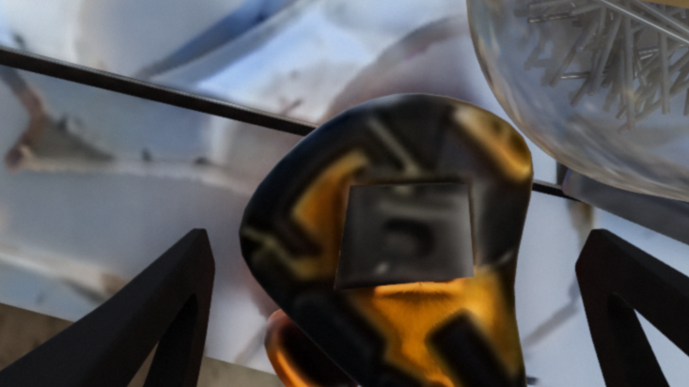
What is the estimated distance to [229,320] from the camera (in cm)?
14.9

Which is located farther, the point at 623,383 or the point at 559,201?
the point at 559,201

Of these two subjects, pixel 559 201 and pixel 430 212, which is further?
pixel 559 201

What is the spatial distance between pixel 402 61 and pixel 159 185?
82 mm

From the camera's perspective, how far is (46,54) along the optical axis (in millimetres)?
136

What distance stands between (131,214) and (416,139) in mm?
93

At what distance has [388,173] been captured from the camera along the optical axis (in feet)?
0.36

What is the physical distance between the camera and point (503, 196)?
11.0 cm

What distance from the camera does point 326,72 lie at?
0.14 metres

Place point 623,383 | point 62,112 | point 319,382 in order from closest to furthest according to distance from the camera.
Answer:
point 623,383 → point 319,382 → point 62,112

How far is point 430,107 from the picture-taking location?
108mm

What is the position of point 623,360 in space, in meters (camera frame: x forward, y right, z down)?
(0.099, 0.058, 0.035)

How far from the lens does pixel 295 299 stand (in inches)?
4.46

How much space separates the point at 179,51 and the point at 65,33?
0.03 m

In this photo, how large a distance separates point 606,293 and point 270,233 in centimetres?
7.7

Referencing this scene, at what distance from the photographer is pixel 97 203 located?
0.15m

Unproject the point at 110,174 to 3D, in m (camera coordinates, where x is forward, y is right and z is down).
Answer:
(0.146, -0.072, -0.006)
